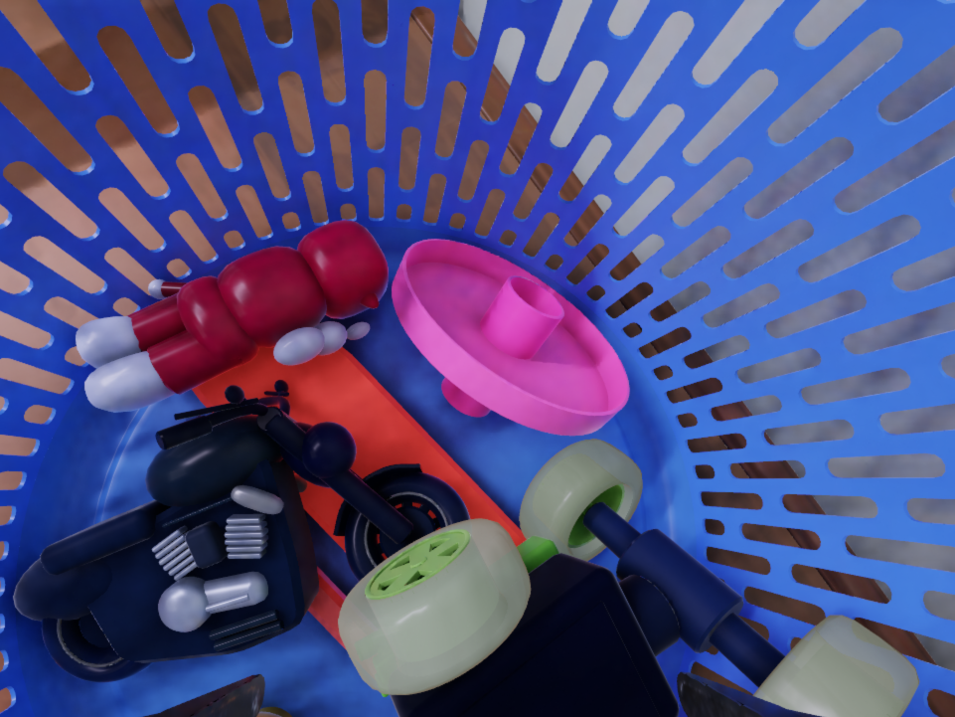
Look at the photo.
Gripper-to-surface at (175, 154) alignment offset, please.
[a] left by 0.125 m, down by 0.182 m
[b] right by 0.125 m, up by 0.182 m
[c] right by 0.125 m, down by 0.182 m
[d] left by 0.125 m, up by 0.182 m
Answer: d
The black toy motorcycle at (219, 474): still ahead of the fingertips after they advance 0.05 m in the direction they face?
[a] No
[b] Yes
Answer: b
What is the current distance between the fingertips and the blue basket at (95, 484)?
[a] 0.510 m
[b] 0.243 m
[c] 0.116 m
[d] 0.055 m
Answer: b
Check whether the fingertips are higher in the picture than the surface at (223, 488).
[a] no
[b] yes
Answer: a
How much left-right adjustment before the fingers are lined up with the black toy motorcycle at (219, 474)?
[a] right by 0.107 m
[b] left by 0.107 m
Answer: b
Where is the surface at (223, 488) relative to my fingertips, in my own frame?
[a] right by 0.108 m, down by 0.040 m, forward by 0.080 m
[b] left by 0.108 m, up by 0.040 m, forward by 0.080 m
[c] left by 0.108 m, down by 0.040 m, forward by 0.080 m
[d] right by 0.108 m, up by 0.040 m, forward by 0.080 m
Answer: b
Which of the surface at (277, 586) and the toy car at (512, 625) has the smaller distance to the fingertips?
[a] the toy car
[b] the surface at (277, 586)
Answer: a
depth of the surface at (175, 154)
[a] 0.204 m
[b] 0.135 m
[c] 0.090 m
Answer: a
